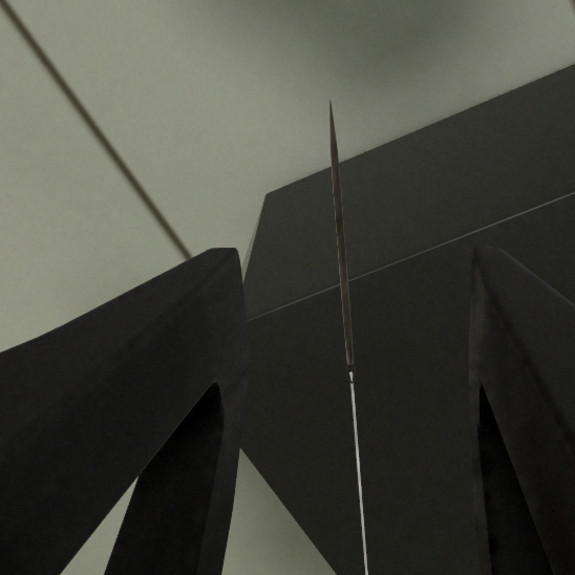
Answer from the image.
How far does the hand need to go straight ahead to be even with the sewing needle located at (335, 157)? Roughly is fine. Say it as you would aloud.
One centimetre.
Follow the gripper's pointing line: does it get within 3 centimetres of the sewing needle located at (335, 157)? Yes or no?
Yes.
